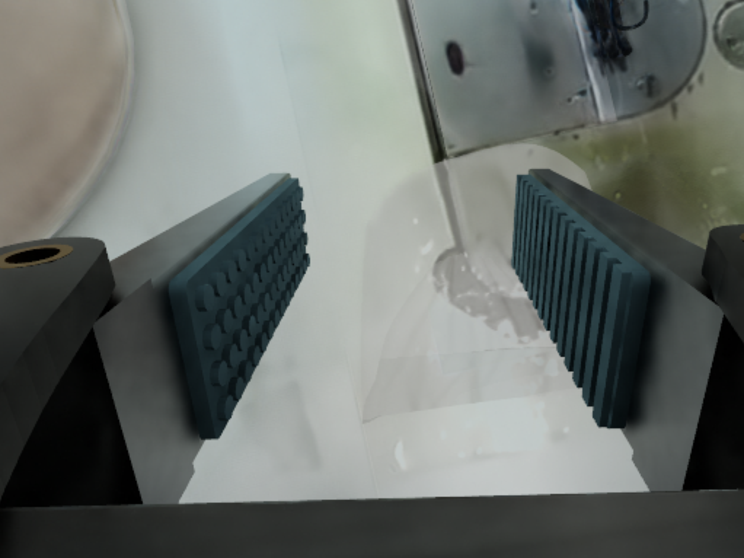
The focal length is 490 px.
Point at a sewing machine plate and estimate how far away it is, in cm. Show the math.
Pixel: (511, 38)
Edge pixels: (426, 66), (594, 27)
Size in pixels = sqrt((594 - 426)**2 + (66 - 27)**2) = 172 px
Actual size ~ 6.0 cm
Depth = focal length * actual size / size in pixels = 490 * 6.0 / 172 = 17.1 cm
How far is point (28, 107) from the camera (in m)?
0.147
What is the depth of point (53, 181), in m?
0.153
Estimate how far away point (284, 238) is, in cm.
9.3
